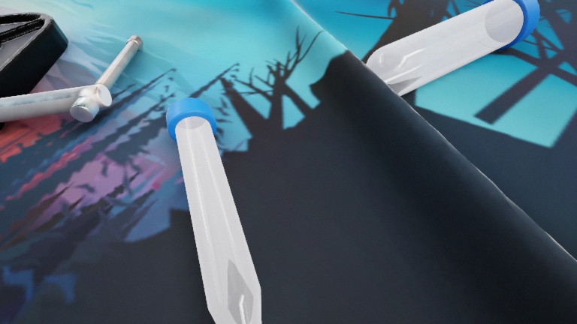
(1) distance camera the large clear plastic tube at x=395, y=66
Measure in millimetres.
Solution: 128
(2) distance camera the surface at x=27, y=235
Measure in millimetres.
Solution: 109
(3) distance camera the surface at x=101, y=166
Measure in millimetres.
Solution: 131
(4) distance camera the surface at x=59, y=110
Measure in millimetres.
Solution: 142
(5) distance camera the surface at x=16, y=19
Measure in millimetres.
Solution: 217
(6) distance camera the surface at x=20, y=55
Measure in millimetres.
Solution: 171
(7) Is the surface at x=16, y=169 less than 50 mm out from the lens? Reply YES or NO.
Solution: NO
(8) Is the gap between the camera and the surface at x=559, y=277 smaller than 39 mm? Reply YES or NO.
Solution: NO
